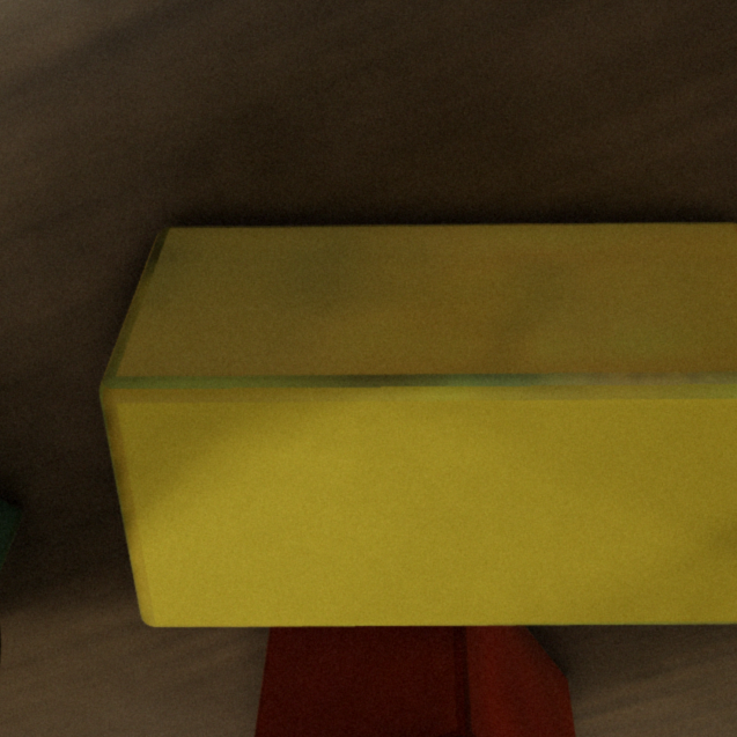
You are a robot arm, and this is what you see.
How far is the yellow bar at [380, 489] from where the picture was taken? Looks like 4.2 inches.
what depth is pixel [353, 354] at 4.1 inches, roughly.
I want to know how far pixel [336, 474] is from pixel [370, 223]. 1.2 inches or so.
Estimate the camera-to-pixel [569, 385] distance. Somewhere near 3.9 inches.
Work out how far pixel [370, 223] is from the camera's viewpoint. I'd estimate 4.9 inches.
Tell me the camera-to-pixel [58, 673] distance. I'd say 6.5 inches.
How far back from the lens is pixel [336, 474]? Looks like 4.2 inches.
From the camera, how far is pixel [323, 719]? Around 5.5 inches.
